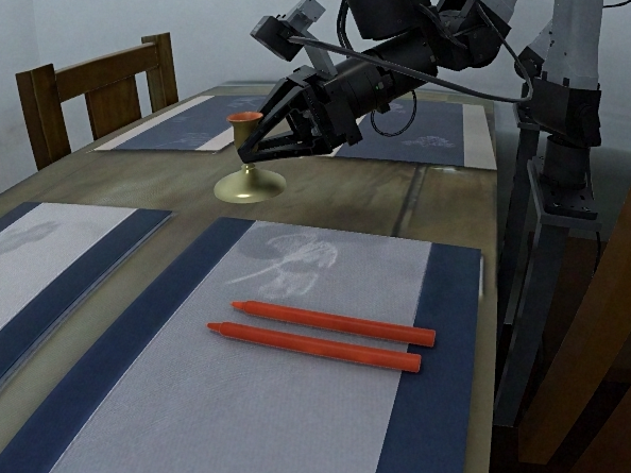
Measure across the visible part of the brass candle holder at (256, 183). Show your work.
Physical size ≈ 6.8 cm
Edges: (216, 182), (286, 182)
Size in pixels = 286 - 216 = 70 px
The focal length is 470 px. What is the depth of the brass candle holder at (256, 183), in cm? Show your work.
Depth = focal length × physical size / size in pixels = 470 × 6.8 / 70 = 45.7 cm
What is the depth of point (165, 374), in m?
0.313
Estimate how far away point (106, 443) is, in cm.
25.5
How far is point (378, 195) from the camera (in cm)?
59.7
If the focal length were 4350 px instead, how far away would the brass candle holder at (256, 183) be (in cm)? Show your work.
Depth = focal length × physical size / size in pixels = 4350 × 6.8 / 70 = 422.6 cm
